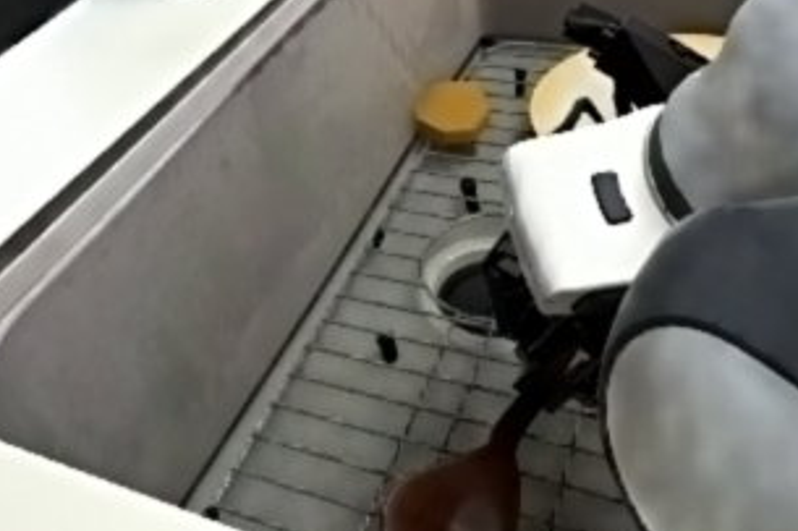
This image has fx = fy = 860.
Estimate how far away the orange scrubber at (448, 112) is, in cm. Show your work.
Real size ≈ 6.7 cm
Endpoints: (416, 112), (489, 112)
Size in the image = 489 - 416 = 73 px
Depth = focal length · real size / size in the image = 860 · 6.7 / 73 = 78.9 cm
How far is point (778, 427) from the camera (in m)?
0.16
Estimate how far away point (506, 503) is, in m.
0.44
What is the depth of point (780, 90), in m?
0.24
